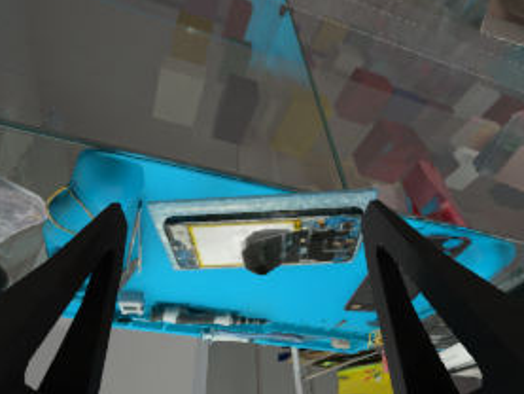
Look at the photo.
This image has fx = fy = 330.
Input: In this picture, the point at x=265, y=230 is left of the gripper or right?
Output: right
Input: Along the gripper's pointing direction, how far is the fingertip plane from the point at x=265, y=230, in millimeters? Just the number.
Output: 91
